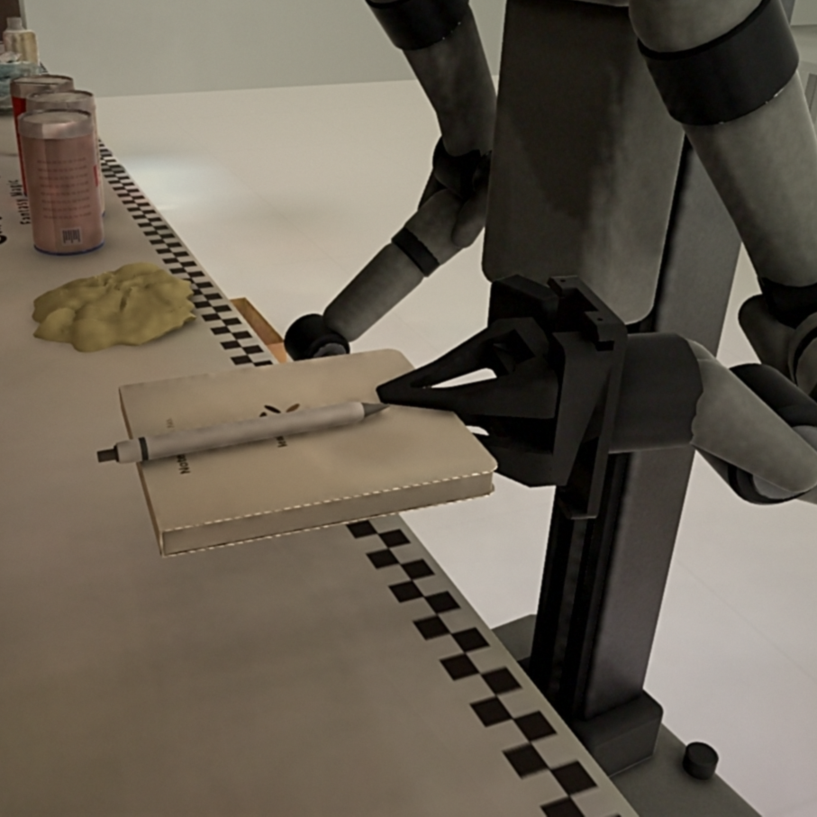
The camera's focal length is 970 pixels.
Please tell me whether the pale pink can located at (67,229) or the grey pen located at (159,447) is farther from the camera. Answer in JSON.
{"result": "pale pink can"}
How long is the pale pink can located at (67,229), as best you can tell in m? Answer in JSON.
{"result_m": 0.105}
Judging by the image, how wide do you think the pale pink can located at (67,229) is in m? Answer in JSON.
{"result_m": 0.064}
